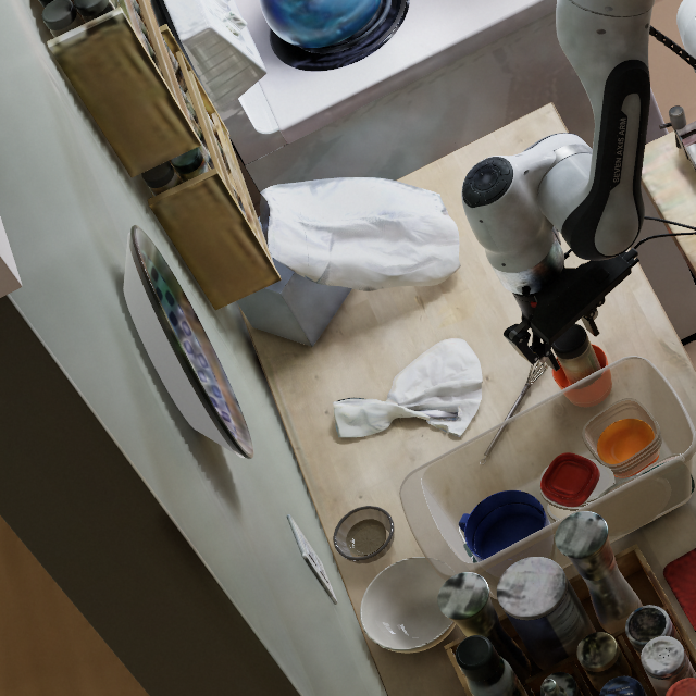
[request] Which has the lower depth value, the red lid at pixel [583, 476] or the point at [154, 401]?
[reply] The point at [154, 401], I think.
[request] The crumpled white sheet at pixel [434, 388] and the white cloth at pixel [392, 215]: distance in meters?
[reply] Straight line: 0.27 meters.
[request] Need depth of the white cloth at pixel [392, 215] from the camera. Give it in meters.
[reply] Around 3.49 meters.
